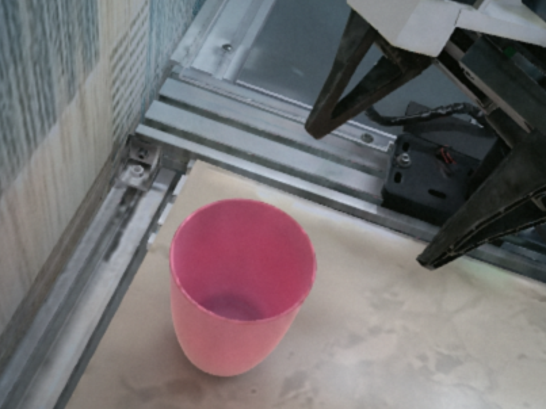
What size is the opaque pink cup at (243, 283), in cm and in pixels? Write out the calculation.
Real size ≈ 10.5 cm
Edges: (243, 199), (243, 372)
Size in the image = 372 - 199 = 173 px
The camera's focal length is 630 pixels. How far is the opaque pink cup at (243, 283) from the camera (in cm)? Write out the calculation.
Distance = focal length · real size / size in the image = 630 · 10.5 / 173 = 38.2 cm
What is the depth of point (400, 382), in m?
0.440
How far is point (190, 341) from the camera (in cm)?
36.2
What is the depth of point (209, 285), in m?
0.422
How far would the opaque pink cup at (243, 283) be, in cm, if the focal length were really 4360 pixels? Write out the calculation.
Distance = focal length · real size / size in the image = 4360 · 10.5 / 173 = 264.6 cm
